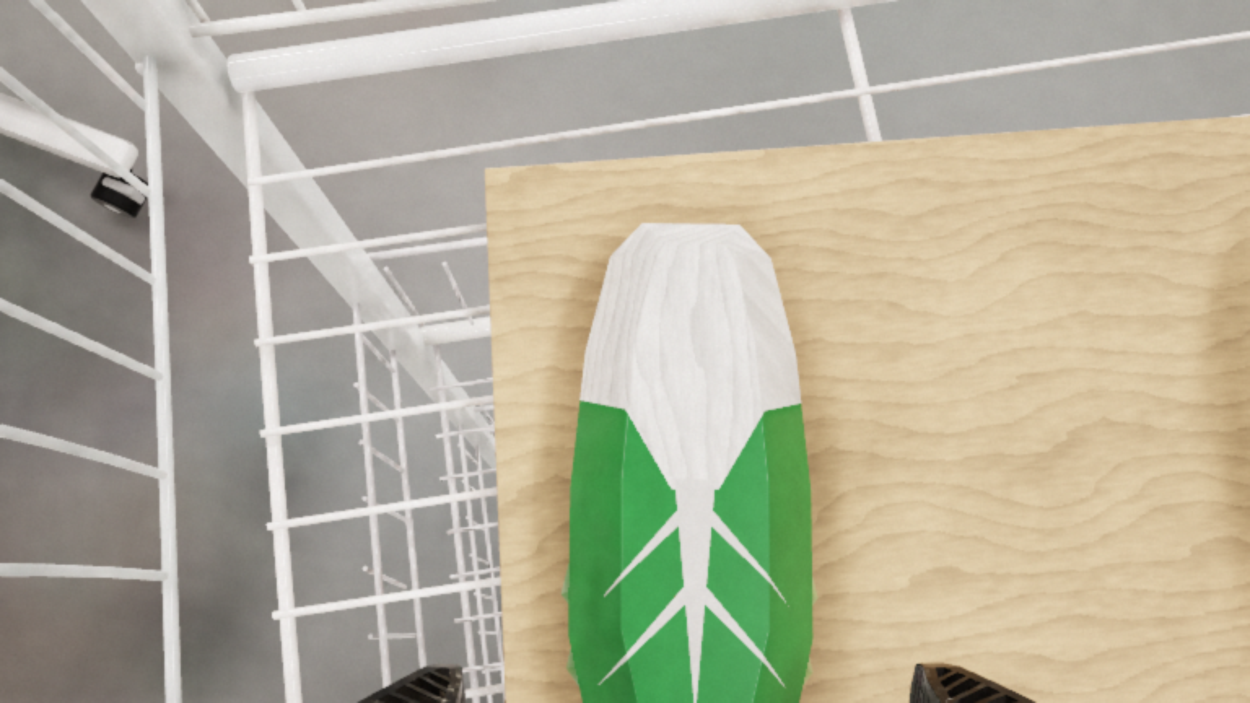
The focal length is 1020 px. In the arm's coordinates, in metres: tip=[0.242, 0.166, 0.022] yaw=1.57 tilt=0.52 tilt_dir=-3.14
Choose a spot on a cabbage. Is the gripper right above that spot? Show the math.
Cabbage: pixel (703, 332)
Spot straight below the gripper: (675, 657)
Offset right in the image ≈ 0.006 m
Offset up in the image ≈ 0.064 m
Image right, in the arm's axes = (cos(yaw), sin(yaw)) = (cos(1.57), sin(1.57)) = (0.001, 1.000)
Image up, in the arm's axes = (-sin(yaw), cos(yaw)) = (-1.000, 0.001)
Move = offset right × image right + offset up × image up = 0.006 × (0.001, 1.000) + 0.064 × (-1.000, 0.001) = (-0.064, 0.006) m
Target = tip + move = (0.242, 0.166) + (-0.064, 0.006) = (0.178, 0.172) m
Distance to move = √((-0.064)² + 0.006²) = 0.064 m
Lined up (within 0.02 m)? 0.064 ≥ 0.02, so no
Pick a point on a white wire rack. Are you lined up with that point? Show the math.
White wire rack: pixel (253, 140)
Spot straight below the gripper: (675, 657)
Offset right in the image ≈ -0.110 m
Offset up in the image ≈ 0.132 m
Image right, in the arm's axes = (cos(yaw), sin(yaw)) = (cos(1.57), sin(1.57)) = (0.001, 1.000)
Image up, in the arm's axes = (-sin(yaw), cos(yaw)) = (-1.000, 0.001)
Move = offset right × image right + offset up × image up = -0.110 × (0.001, 1.000) + 0.132 × (-1.000, 0.001) = (-0.132, -0.110) m
Target = tip + move = (0.242, 0.166) + (-0.132, -0.110) = (0.110, 0.056) m
Distance to move = √((-0.132)² + (-0.110)²) = 0.172 m
Lined up (within 0.02 m)? 0.172 ≥ 0.02, so no
